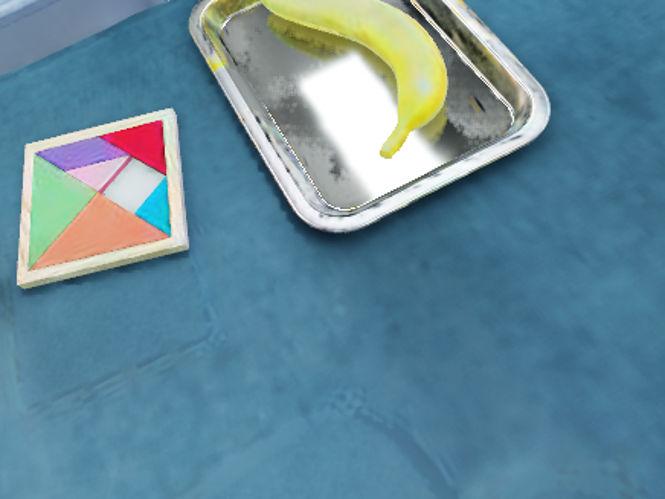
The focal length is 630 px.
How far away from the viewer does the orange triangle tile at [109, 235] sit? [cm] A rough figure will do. 43 centimetres
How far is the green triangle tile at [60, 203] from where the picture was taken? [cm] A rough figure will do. 45 centimetres
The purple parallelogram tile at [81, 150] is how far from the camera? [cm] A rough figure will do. 46 centimetres
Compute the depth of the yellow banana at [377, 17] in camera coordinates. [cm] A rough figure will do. 44 centimetres
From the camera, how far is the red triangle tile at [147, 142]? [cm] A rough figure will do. 46 centimetres
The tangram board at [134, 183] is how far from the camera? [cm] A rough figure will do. 45 centimetres
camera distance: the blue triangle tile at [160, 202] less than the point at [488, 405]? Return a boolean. false
